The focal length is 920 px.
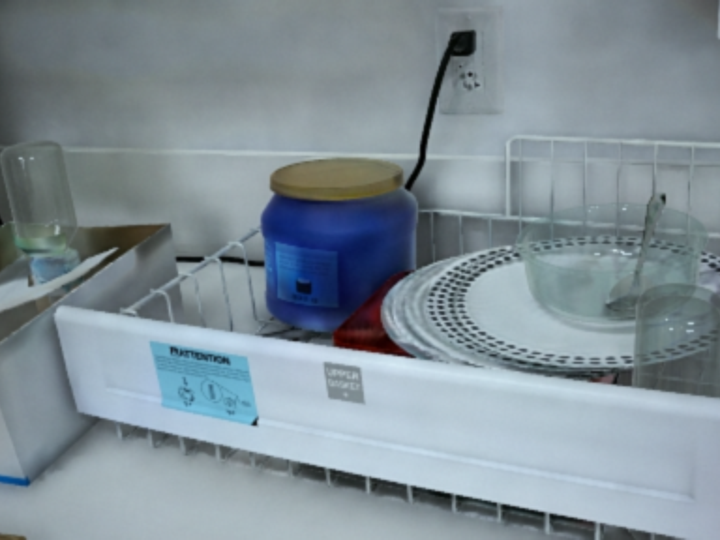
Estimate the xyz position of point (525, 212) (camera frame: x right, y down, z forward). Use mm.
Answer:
(188, -65, 1040)

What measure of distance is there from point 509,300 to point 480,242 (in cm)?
24.9

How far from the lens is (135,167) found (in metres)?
1.22

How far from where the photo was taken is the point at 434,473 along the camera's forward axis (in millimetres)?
652

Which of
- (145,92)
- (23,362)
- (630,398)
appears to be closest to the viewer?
(630,398)

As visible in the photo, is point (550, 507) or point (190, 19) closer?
point (550, 507)

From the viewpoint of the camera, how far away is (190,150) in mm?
1189

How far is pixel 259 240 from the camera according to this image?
46.82 inches

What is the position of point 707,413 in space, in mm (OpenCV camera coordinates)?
(208, 86, 548)

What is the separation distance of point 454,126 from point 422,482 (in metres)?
0.51

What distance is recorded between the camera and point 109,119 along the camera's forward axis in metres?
1.23

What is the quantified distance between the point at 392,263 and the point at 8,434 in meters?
0.41

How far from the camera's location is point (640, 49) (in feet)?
3.11

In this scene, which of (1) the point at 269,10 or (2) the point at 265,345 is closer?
(2) the point at 265,345

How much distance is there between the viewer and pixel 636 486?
0.59 metres

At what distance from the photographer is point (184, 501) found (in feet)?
2.39

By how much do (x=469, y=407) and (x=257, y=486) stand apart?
21.5 cm
